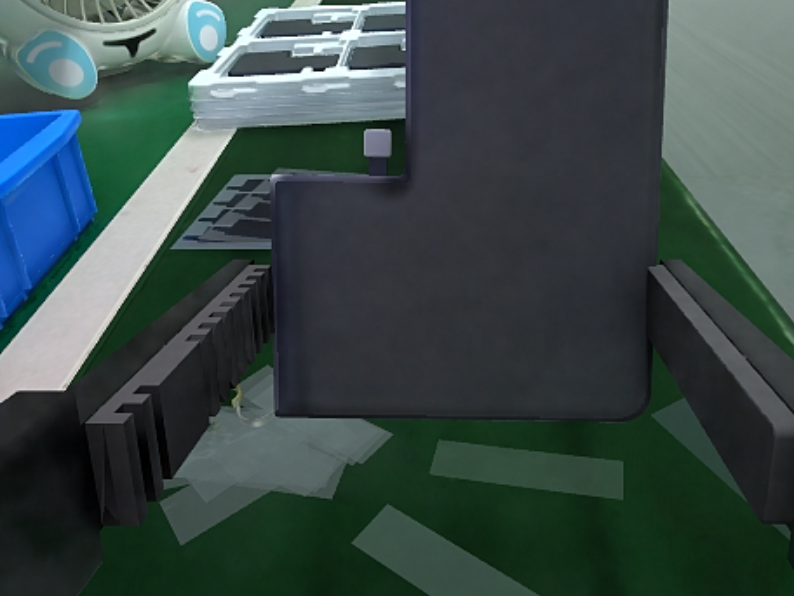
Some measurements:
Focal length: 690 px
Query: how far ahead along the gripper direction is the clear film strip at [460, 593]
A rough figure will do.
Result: Roughly 0.04 m ahead of the tips.
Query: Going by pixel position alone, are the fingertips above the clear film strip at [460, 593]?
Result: Yes.
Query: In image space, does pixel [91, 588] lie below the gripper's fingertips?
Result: Yes.
